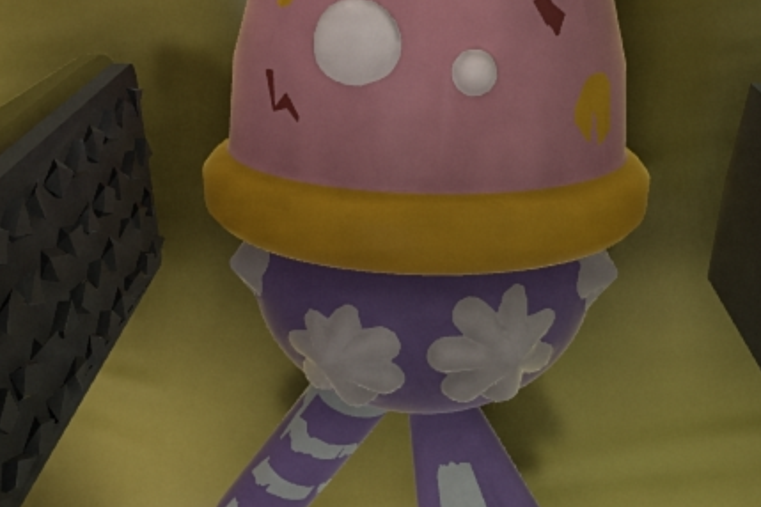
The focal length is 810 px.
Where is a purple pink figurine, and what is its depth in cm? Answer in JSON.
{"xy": [407, 112], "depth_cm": 6.9}
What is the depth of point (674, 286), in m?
0.12
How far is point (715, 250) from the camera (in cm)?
9.5
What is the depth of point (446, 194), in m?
0.07
